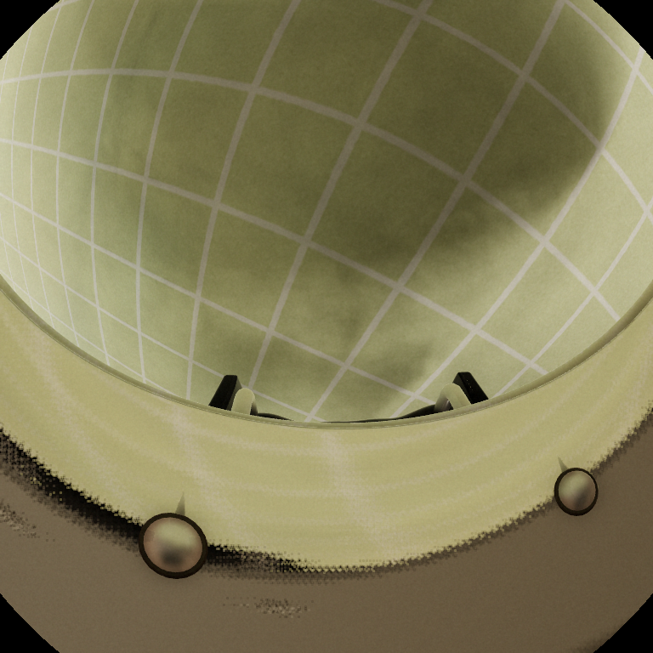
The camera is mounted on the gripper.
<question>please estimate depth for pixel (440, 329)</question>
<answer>I'd say 11.6 cm.</answer>
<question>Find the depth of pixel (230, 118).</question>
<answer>8.1 cm, roughly.</answer>
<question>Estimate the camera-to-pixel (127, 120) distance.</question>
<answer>8.2 cm, roughly.</answer>
